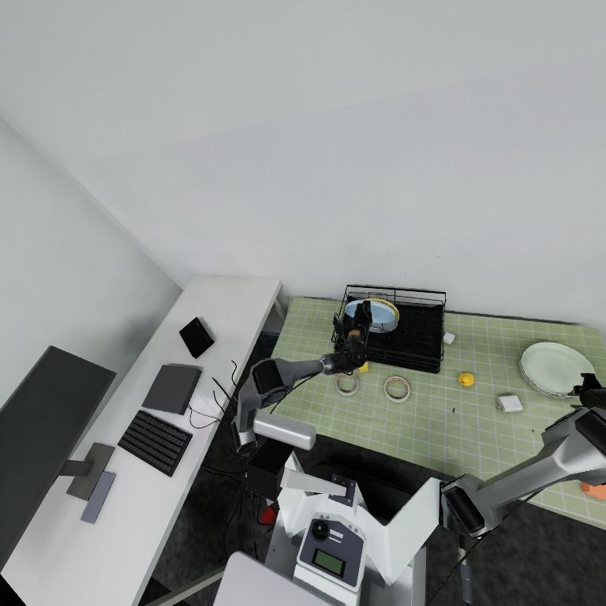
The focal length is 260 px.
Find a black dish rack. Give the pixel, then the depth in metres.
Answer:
(398, 307), 1.169 metres

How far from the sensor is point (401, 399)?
94.3cm

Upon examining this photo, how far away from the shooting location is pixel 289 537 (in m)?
0.79

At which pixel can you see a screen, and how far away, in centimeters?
[31,468], 85.8 centimeters

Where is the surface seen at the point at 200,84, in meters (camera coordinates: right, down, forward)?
(-0.276, -0.585, 0.694)

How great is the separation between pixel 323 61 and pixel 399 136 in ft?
0.80

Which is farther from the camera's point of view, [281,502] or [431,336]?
[431,336]

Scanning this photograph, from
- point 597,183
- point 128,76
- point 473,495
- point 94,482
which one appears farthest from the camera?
point 94,482

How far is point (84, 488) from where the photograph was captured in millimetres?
998

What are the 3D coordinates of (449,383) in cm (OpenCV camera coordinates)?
(53.5, 29.6, 94.5)

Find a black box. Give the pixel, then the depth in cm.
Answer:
[196,329], 128.4 cm

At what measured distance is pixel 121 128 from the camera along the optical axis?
0.88m

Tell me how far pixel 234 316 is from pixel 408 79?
42.89 inches

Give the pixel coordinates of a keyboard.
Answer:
(142,434)

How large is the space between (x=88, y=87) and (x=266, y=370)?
39.99 inches

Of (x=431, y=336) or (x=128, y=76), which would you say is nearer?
(x=128, y=76)

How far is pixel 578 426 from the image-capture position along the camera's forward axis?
445mm

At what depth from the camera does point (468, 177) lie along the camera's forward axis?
0.69 meters

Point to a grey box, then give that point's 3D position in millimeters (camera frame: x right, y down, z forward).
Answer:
(178, 387), at (-535, 362, 1115)

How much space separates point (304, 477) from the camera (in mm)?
374

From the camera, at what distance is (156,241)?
1.42 meters

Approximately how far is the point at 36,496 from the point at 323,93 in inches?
59.68
